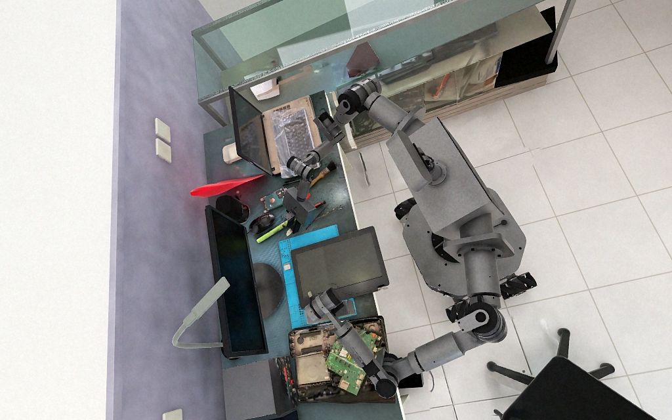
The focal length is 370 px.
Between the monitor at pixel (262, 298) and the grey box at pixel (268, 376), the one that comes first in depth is the grey box.
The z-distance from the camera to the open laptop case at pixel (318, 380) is 4.3 feet.
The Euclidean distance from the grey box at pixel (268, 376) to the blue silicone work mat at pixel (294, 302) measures 1.0 feet.
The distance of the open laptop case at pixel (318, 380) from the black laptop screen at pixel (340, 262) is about 1.4 feet.
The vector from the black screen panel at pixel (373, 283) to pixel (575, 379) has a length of 3.0 feet.
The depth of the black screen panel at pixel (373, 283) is 4.6 feet.
